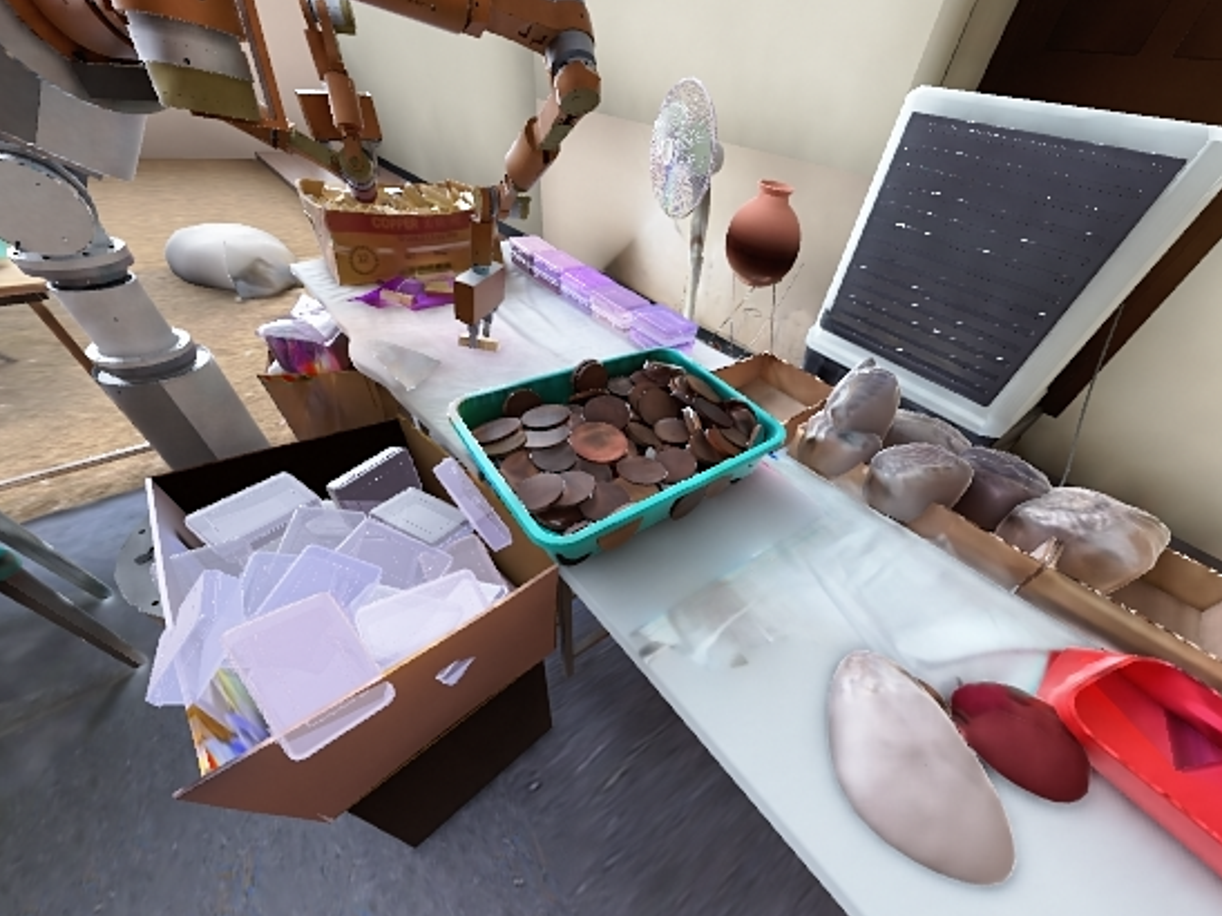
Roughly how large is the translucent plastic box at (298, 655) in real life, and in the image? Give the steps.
Actual size ~ 15.2 cm
Edges: (272, 612), (345, 732)
Size in the image = sqrt((345 - 272)**2 + (732 - 612)**2) = 140 px
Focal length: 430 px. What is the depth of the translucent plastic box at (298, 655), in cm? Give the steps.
Distance = focal length * actual size / size in the image = 430 * 15.2 / 140 = 46.7 cm
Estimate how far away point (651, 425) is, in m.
0.801
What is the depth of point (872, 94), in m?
1.594
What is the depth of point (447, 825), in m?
0.972
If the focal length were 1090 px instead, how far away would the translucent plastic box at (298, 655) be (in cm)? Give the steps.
Distance = focal length * actual size / size in the image = 1090 * 15.2 / 140 = 118.3 cm
